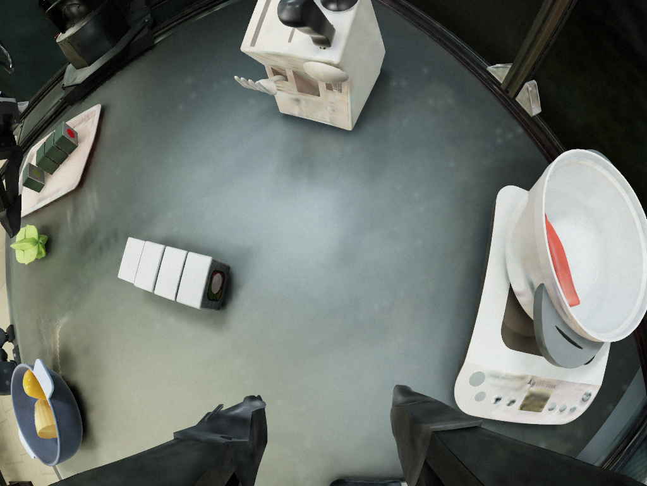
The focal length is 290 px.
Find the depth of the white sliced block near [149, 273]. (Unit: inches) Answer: Roughly 7.5in.
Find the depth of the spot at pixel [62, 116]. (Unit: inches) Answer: Roughly 13.0in.
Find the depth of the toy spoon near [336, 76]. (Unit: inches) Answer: Roughly 6.2in.
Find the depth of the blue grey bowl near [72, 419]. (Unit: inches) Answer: Roughly 6.7in.
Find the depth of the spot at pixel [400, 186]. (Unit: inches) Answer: Roughly 9.2in.
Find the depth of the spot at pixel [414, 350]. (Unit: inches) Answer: Roughly 7.8in.
